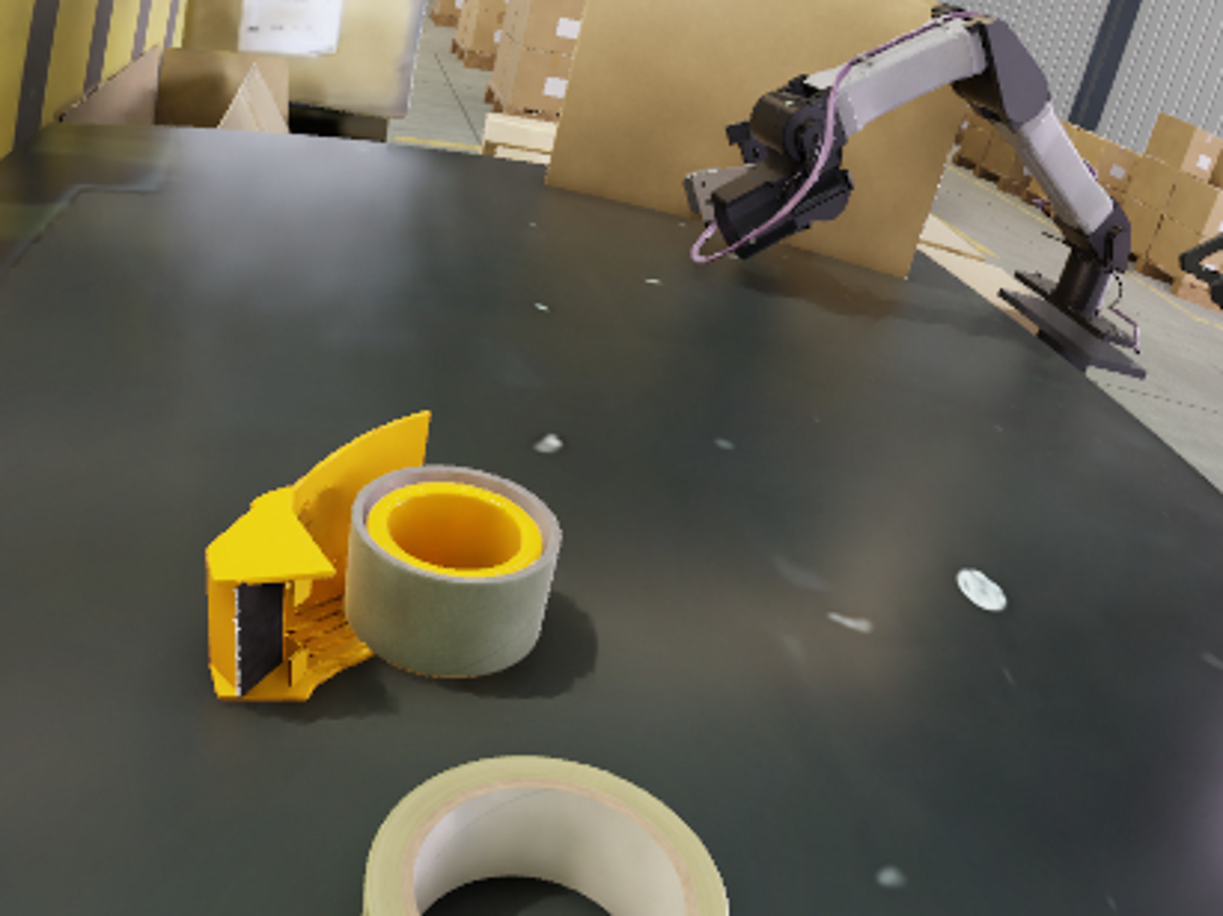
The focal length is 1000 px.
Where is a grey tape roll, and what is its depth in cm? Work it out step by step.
Pixel: (427, 611)
Edges: (348, 562), (549, 582)
Apparent size = √((549 − 348)² + (582 − 562)²) = 202 px
Actual size ≈ 7.9 cm
Depth = focal length × actual size ÷ apparent size = 1000 × 7.9 ÷ 202 = 39.1 cm
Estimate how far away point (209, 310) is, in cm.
61.8
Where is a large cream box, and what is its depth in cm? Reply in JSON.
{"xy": [275, 4], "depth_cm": 169.7}
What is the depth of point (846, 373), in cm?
78.8
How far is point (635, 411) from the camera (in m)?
0.63
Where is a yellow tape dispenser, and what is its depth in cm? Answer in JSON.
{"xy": [281, 629], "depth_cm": 35.7}
